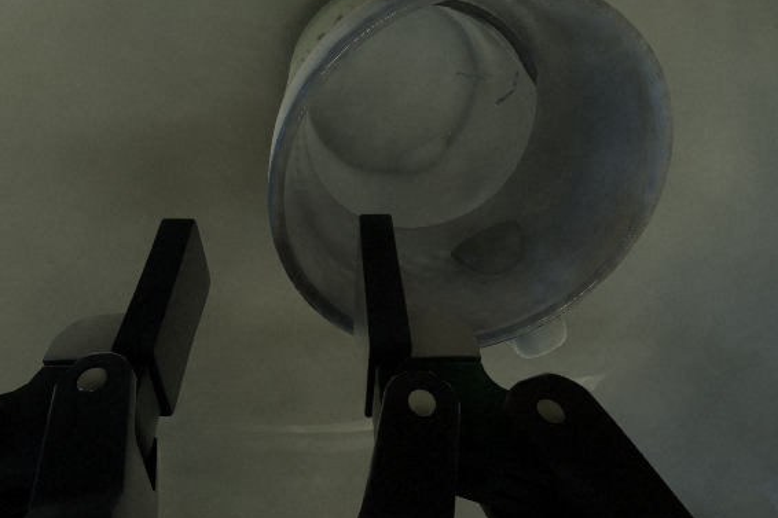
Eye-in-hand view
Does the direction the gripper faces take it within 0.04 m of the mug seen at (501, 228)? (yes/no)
No
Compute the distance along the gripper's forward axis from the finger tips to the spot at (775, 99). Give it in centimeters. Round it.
Ignoring sideways offset, the spot at (775, 99) is ahead of the fingertips along the approach axis by 10 cm.
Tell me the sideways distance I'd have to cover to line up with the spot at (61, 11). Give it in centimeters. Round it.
The left/right displacement of the spot at (61, 11) relative to the tool tip is 8 cm left.
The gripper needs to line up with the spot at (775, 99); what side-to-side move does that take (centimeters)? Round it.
Taken left-right from the claw, the spot at (775, 99) is located 19 cm right.
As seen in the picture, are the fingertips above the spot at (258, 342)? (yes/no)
Yes.
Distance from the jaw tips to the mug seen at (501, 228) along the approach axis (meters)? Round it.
In the gripper's forward direction, the gap from the tips to the mug seen at (501, 228) measures 0.03 m.
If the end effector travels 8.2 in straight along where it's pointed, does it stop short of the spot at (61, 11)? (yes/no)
No
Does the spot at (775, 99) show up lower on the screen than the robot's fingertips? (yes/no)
No.
